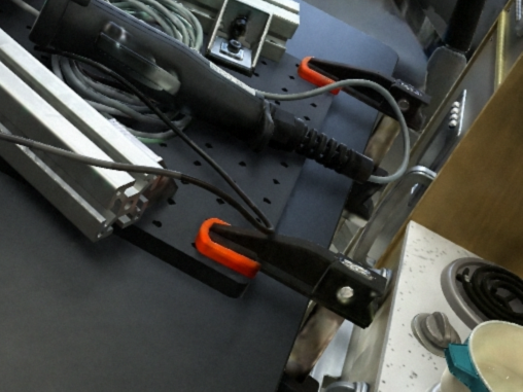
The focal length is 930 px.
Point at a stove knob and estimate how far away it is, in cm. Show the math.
Location: (441, 329)
Edge pixels: (428, 336), (450, 324)
Size in pixels = √((450 − 428)² + (336 − 324)²) = 25 px
Physical size ≈ 2.5 cm
Depth = focal length × physical size ÷ size in pixels = 930 × 2.5 ÷ 25 = 93.0 cm
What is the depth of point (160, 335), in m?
0.478
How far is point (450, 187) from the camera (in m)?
1.026
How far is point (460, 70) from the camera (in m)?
1.420
